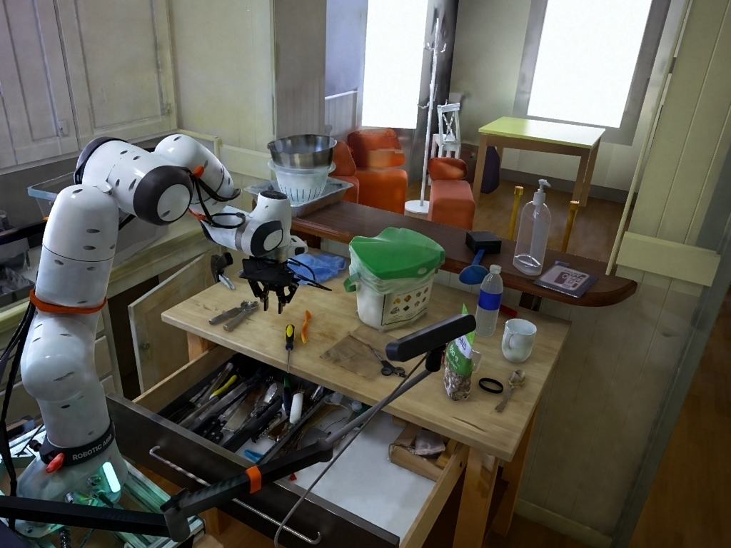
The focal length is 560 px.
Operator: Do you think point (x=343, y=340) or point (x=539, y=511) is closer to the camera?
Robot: Point (x=343, y=340) is nearer the lens.
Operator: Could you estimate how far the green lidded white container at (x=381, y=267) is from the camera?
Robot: Roughly 1.5 m.
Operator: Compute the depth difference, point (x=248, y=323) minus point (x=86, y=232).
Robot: Roughly 0.7 m farther from the camera.
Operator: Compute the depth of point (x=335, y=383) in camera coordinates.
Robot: Looks like 1.4 m.
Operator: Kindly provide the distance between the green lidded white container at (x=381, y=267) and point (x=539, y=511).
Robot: Around 1.3 m, point to point.
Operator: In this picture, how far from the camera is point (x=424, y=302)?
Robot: Around 1.7 m.
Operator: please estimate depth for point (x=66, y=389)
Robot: Its depth is about 0.9 m.
